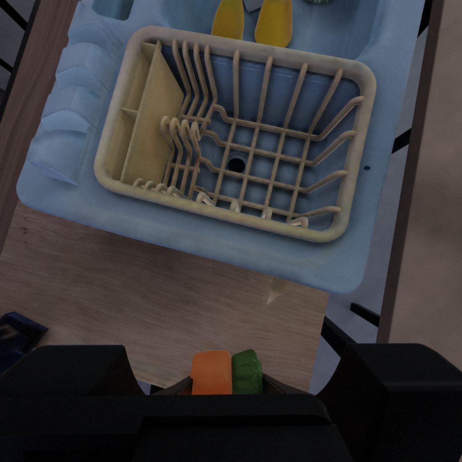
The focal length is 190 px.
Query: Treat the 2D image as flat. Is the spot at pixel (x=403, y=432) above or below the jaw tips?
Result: Below.
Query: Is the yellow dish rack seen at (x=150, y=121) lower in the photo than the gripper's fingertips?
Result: No.
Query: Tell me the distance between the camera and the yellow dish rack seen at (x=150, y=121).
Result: About 154 mm.
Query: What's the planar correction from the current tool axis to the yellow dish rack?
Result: 59 mm left, 177 mm up.
